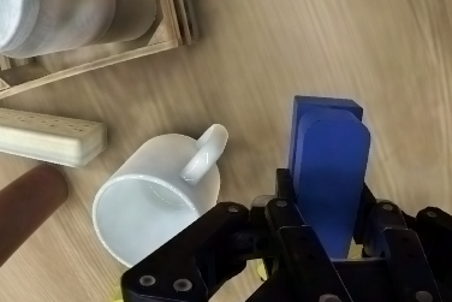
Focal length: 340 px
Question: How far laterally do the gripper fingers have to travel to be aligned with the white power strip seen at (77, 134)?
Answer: Left 17.2 centimeters.

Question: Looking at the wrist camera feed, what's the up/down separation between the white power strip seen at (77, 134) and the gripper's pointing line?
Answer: Up 0.7 centimeters.

